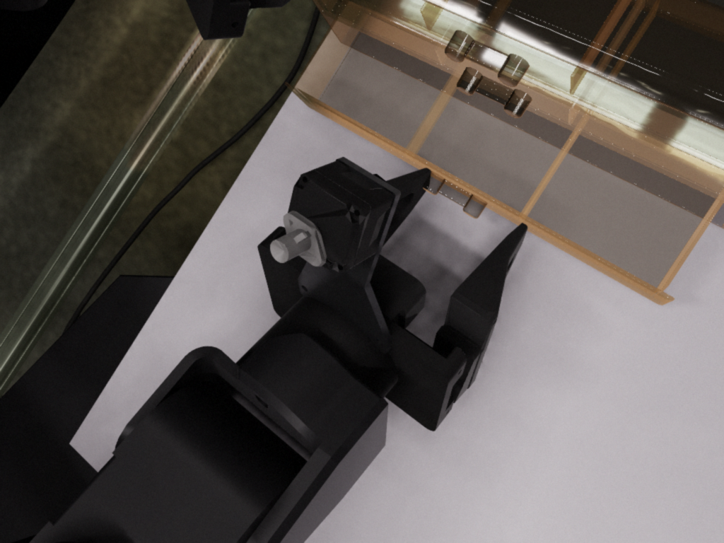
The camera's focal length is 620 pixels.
camera to the point at x=520, y=448 distance pls
Report lengths in inches. A rough figure will do.
I'd say 12 in.
The point at x=62, y=365 is how far from the point at x=520, y=448? Report lengths in inches. A rough figure will do.
Approximately 28 in.
Which is closer: the point at x=310, y=247, the point at x=62, y=365?
The point at x=310, y=247 is closer to the camera.
Which is farther away in this picture, the point at x=90, y=165 or the point at x=270, y=362?
It's the point at x=90, y=165.
